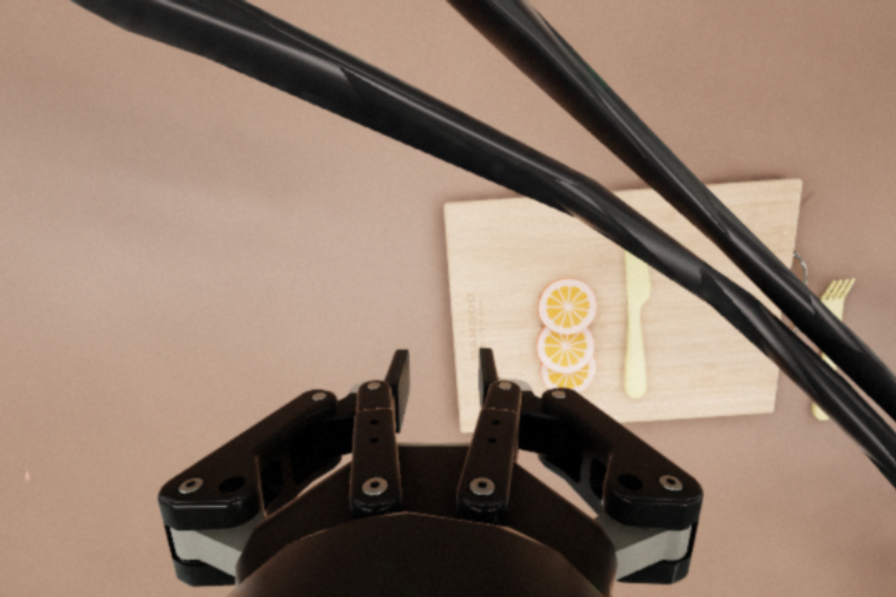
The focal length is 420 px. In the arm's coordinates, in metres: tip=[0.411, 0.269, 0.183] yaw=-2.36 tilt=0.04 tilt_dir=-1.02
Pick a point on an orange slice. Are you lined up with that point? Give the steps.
Orange slice: at (551, 382)
Where the gripper would land: (449, 278)
Error right in the image ≈ 0.102 m
Error up in the image ≈ -0.105 m
Image right, in the arm's axes = (cos(yaw), sin(yaw)) = (cos(-2.36), sin(-2.36)) = (-0.710, -0.704)
Image up, in the arm's axes = (-sin(yaw), cos(yaw)) = (0.704, -0.710)
Move = error right × image right + error up × image up = 0.102 × (-0.710, -0.704) + (-0.105) × (0.704, -0.710) = (-0.146, 0.003) m
Target = tip + move = (0.411, 0.269) + (-0.146, 0.003) = (0.265, 0.272) m
Length of the move = √((-0.146)² + 0.003²) = 0.146 m
Lined up (within 0.02 m)? 0.146 ≥ 0.02, so no
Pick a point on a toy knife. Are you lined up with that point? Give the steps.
Toy knife: at (642, 281)
Where the gripper would land: (449, 278)
Error right in the image ≈ 0.184 m
Error up in the image ≈ -0.002 m
Image right, in the arm's axes = (cos(yaw), sin(yaw)) = (cos(-2.36), sin(-2.36)) = (-0.710, -0.704)
Image up, in the arm's axes = (-sin(yaw), cos(yaw)) = (0.704, -0.710)
Move = error right × image right + error up × image up = 0.184 × (-0.710, -0.704) + (-0.002) × (0.704, -0.710) = (-0.132, -0.128) m
Target = tip + move = (0.411, 0.269) + (-0.132, -0.128) = (0.279, 0.141) m
Length of the move = √((-0.132)² + (-0.128)²) = 0.184 m
Lined up (within 0.02 m)? 0.184 ≥ 0.02, so no
